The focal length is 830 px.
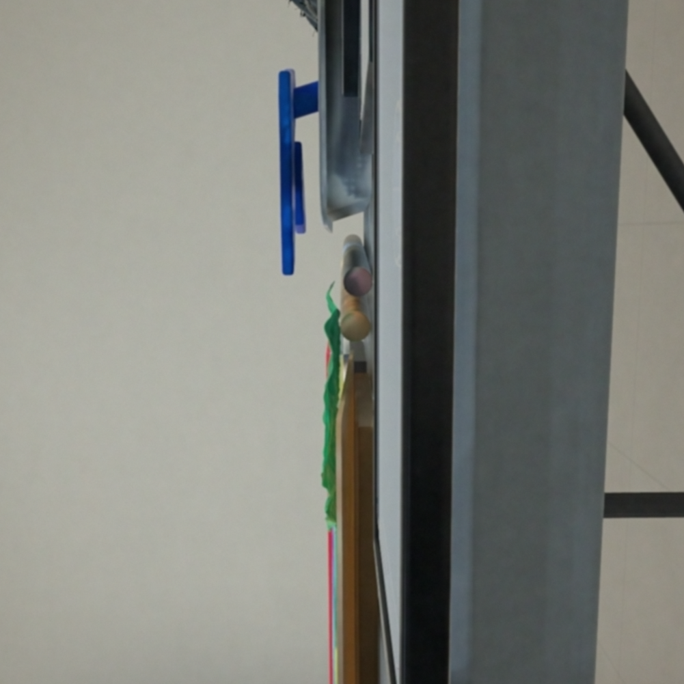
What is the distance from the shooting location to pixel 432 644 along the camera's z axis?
15.9cm

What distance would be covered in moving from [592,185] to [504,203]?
0.03 metres

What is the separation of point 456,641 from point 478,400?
59 millimetres

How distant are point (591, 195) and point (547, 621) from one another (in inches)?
4.12

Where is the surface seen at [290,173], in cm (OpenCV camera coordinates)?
(-4.1, -13.3, 66.3)

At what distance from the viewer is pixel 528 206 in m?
0.18

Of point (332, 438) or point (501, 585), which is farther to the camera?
point (332, 438)

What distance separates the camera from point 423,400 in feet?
0.50

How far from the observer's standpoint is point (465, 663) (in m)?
0.19

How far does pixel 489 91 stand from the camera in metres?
0.18

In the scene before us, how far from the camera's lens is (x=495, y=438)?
0.19 m

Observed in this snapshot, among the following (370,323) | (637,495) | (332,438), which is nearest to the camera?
(332,438)

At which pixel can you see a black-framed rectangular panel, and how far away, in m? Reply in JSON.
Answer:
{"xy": [407, 61], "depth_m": 0.146}

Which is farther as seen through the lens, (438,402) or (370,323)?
(370,323)

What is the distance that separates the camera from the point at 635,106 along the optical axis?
0.54m

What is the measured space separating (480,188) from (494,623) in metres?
0.10

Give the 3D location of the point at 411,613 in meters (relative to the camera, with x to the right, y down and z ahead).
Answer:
(0.014, 0.053, 0.158)

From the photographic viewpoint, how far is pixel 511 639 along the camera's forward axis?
19.7cm

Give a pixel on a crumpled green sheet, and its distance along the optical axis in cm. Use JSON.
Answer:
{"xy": [328, 415], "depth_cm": 52.3}
